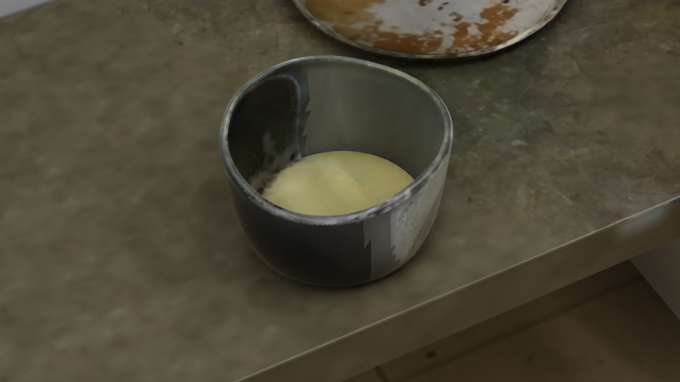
Who is nearer to the camera, pixel 251,211 or pixel 457,35?
Answer:
Pixel 251,211
What's the as-the-crow-flies distance from pixel 363,213 to the metal pot at 313,203?
Answer:
Approx. 0.17 m
distance from camera to the metal pot at 313,203?
Answer:
Approx. 1.61 m
Depth to pixel 349,94, please.
Answer:
Approx. 1.61 m
How far is pixel 335,162 from where the picture was taken?
Answer:
Approx. 1.65 m
For the log: distance between pixel 335,162 and pixel 251,211?
Answer:
Approx. 0.19 m
Depth of pixel 363,213 from the viewer?
Answer:
Approx. 1.45 m
